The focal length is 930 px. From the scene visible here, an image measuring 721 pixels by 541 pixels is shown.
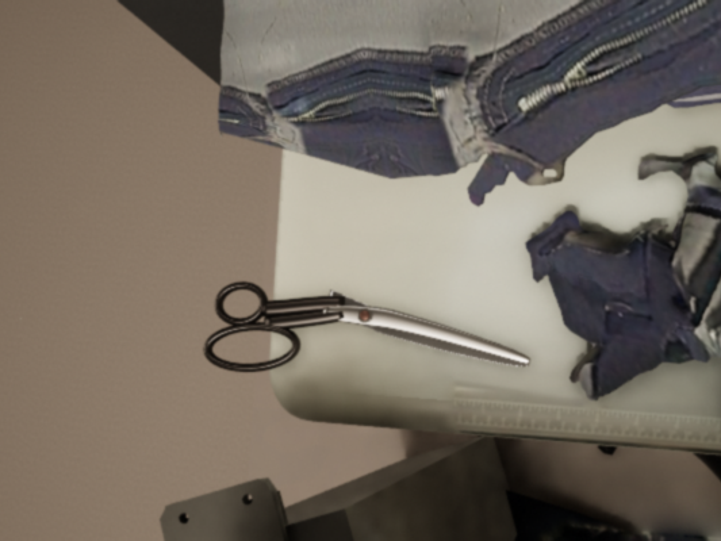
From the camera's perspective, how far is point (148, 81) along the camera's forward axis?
1.603 meters

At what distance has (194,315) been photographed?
5.025ft

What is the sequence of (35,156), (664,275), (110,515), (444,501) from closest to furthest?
(664,275) < (444,501) < (110,515) < (35,156)

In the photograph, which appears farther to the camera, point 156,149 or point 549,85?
point 156,149

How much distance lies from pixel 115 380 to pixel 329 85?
1.120 metres

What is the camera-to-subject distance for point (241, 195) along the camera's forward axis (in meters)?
1.538

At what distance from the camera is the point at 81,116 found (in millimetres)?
1625

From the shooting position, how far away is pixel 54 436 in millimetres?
1563

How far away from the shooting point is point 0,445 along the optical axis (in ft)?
5.197

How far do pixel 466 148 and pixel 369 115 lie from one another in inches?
2.63

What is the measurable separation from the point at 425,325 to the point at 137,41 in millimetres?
1164

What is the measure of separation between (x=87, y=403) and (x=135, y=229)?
0.301 metres

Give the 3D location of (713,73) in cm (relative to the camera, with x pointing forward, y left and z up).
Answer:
(45.6, -17.4, 9.7)

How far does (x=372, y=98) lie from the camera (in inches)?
20.98

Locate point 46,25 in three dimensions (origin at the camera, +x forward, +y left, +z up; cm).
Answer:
(166.3, 55.5, 43.5)

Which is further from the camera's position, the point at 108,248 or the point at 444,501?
the point at 108,248

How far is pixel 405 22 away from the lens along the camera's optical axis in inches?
20.47
